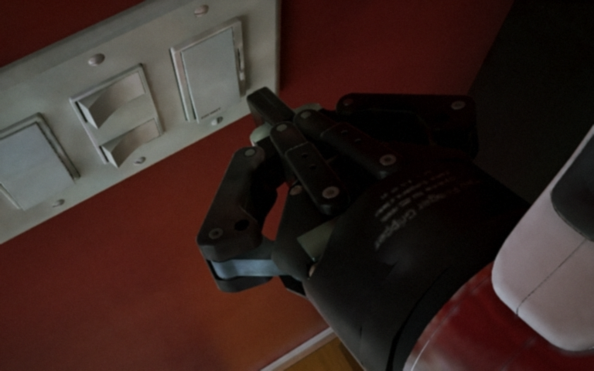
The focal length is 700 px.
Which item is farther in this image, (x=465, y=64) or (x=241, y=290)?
(x=465, y=64)

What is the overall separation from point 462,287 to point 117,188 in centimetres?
25.3

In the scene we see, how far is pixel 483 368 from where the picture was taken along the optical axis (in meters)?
0.162

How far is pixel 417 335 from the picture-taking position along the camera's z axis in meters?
0.188

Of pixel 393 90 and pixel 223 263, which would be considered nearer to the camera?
pixel 223 263

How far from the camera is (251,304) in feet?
2.704

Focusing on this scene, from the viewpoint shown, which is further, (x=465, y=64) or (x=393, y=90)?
(x=465, y=64)

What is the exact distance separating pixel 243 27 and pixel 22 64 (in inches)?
3.84

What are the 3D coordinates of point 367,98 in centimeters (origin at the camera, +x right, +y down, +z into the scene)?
(3.0, -3.7, 30.1)

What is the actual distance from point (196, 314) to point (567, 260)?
591 millimetres

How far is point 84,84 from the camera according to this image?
11.05 inches

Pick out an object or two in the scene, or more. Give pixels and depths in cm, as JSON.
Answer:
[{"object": "paddle light switch", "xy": [39, 178], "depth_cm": 31.5}, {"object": "rocker switch", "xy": [107, 104], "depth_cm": 29.5}]

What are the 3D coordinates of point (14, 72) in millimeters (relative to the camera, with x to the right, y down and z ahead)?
(-103, -41, 255)

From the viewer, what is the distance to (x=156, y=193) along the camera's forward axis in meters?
0.418

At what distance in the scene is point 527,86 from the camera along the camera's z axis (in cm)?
39.9

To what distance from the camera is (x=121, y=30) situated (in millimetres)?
266

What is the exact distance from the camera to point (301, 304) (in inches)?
39.48
